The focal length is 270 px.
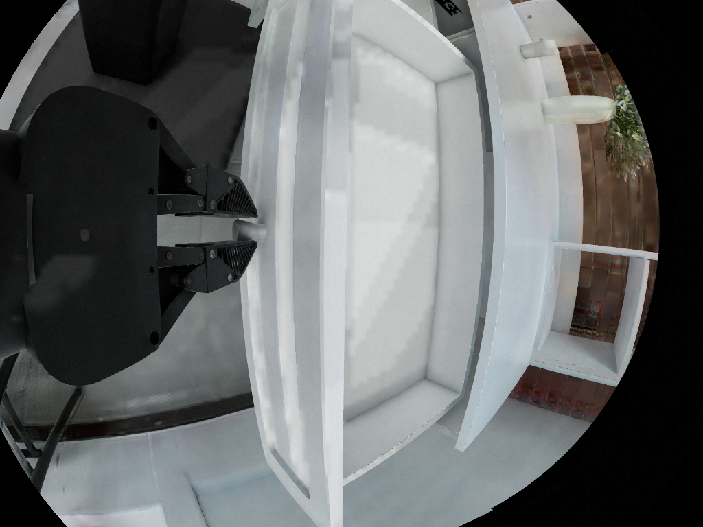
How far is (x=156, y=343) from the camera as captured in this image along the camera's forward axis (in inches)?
2.66

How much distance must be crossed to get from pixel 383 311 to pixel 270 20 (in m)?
0.386

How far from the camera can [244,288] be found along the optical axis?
0.239 meters

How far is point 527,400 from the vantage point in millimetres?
774

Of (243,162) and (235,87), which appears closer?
(243,162)

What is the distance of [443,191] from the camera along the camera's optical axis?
40.4cm

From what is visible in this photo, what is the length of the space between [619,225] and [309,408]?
0.956 metres

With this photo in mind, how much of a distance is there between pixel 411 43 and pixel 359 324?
394mm

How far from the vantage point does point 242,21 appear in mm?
451

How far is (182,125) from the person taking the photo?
437 mm

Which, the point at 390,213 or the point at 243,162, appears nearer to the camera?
the point at 243,162

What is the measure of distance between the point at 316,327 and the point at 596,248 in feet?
2.008

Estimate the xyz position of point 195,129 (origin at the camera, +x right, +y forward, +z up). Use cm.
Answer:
(-33.7, 45.7, 28.9)

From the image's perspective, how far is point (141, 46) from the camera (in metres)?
0.237

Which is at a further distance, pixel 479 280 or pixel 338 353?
pixel 479 280

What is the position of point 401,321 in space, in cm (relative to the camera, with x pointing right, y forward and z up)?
(7.4, 38.2, -8.5)

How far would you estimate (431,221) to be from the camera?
1.321 feet

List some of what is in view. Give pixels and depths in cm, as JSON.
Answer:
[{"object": "white vase", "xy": [551, 109], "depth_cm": 43.4}, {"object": "wide white drawer", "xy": [393, 145], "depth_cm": 33.0}, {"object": "small white cylinder", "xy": [528, 53], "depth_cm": 34.9}]
